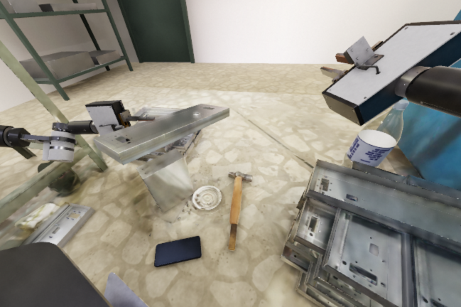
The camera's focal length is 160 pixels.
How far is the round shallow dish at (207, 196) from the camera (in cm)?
69.0
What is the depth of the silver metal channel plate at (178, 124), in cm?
45.8
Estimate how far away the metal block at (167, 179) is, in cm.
55.6
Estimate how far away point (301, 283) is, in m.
0.479
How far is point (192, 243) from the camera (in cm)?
56.8
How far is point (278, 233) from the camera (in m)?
0.588
